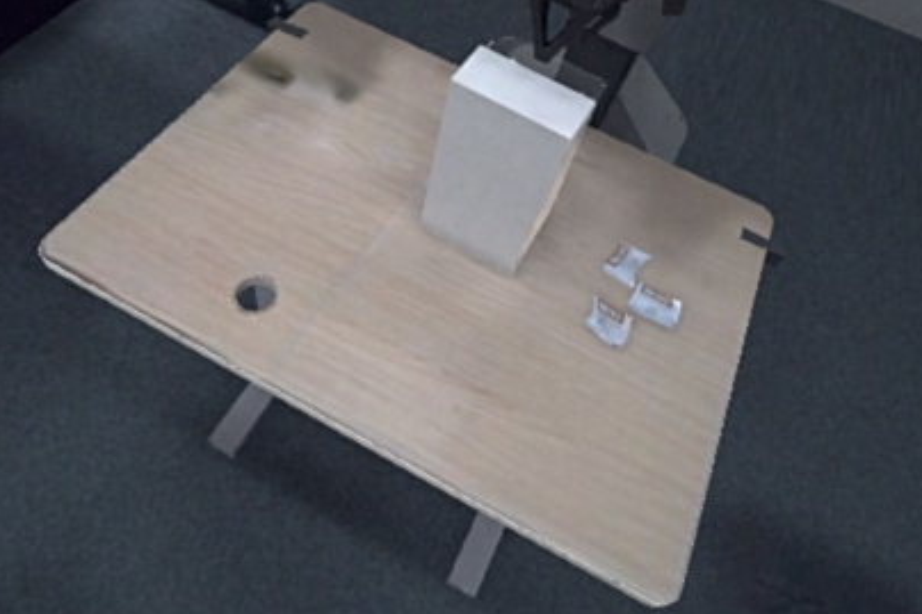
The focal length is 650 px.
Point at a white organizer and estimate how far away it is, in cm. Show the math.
Pixel: (484, 202)
Edges: (440, 123), (563, 179)
Span in the image = sqrt((563 - 440)**2 + (179 - 123)**2) = 135 px
True span ~ 15.3 cm
Distance from the camera = focal length * true span / span in the image = 650 * 15.3 / 135 = 73.7 cm
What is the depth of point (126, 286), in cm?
75.1
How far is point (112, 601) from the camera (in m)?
1.198
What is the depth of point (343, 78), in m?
0.986
